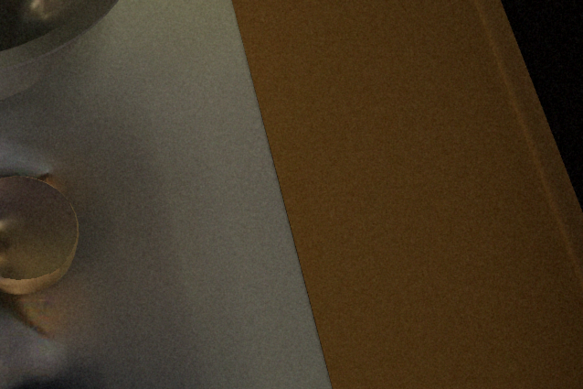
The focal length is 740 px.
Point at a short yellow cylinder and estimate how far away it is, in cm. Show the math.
Location: (11, 247)
Edge pixels: (18, 176), (18, 294)
Size in the image = 294 - 176 = 118 px
Real size ≈ 6.2 cm
Depth = focal length · real size / size in the image = 740 · 6.2 / 118 = 38.9 cm
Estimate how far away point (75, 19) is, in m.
0.360
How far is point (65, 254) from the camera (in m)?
0.383
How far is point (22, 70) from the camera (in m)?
0.376
